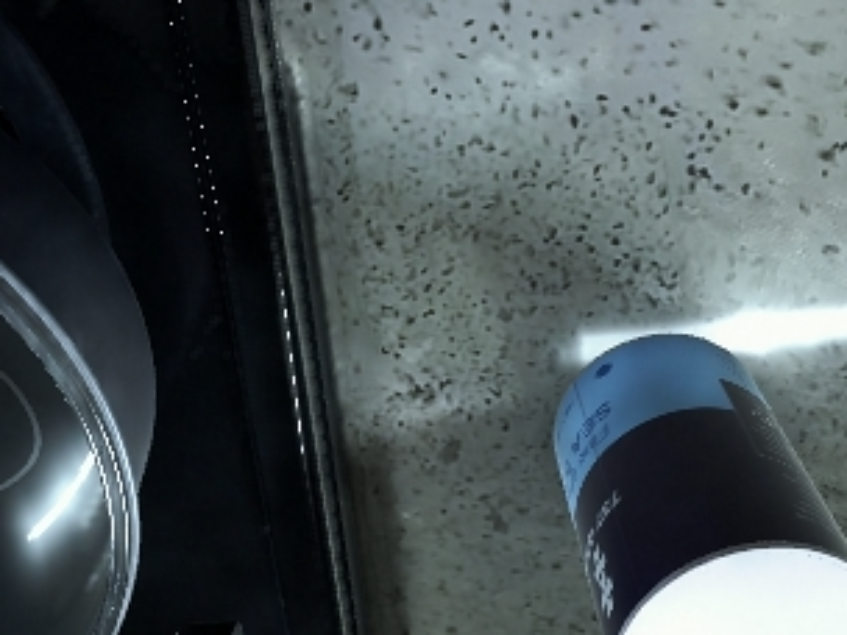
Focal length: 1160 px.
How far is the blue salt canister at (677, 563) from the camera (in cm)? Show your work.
Real size ≈ 8.1 cm
Endpoints: (596, 612), (813, 484)
Apparent size = √((813 - 596)² + (612 - 484)²) = 252 px
Depth = focal length · real size / apparent size = 1160 · 8.1 / 252 = 37.3 cm
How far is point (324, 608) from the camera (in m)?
0.417
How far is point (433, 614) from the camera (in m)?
0.501
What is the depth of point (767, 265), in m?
0.436
